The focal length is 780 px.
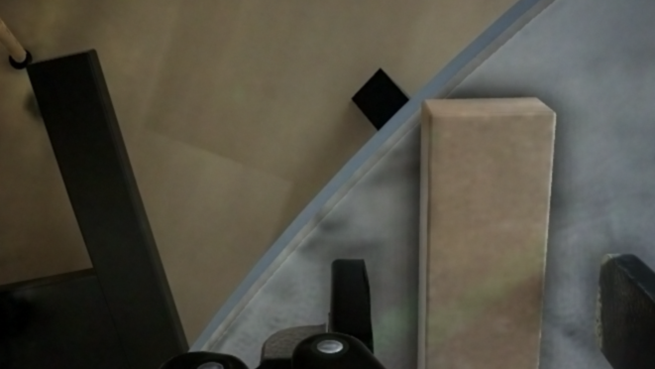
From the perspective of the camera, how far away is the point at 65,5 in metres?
0.890

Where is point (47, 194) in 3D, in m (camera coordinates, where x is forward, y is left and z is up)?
(0.960, 0.347, -0.013)

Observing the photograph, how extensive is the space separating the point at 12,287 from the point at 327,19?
0.481 m

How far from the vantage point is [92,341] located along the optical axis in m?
0.912

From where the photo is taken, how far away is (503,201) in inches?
6.14

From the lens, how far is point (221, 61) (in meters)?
0.909

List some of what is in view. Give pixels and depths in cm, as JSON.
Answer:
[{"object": "chair", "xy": [10, 45], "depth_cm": 85.0}, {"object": "wooden block", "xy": [485, 247], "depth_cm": 15.9}]

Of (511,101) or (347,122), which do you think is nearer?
(511,101)

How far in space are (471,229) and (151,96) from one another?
0.808 meters

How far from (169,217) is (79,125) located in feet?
0.609

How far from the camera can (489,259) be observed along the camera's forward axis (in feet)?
0.524

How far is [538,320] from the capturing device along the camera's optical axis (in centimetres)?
16.4

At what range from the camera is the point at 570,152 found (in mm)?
169

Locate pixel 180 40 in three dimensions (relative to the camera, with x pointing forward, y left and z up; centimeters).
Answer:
(90.2, 17.0, 16.7)

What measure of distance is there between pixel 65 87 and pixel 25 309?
27.1 centimetres

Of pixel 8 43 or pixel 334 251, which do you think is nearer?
pixel 334 251

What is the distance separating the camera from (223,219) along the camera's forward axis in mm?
969

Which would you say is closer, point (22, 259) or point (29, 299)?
point (29, 299)
